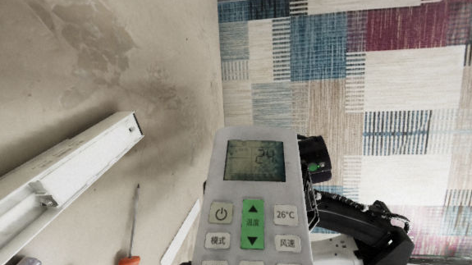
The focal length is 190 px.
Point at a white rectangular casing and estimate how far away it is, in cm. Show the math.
Location: (71, 166)
Edges: (28, 160), (68, 204)
Apparent span = √((68 − 28)² + (204 − 160)²) = 59 px
Real span ≈ 3.6 cm
Distance from the camera = focal length × real span ÷ apparent span = 190 × 3.6 ÷ 59 = 11.6 cm
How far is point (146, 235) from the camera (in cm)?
23.2
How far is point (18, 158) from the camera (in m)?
0.114
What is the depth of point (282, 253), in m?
0.083
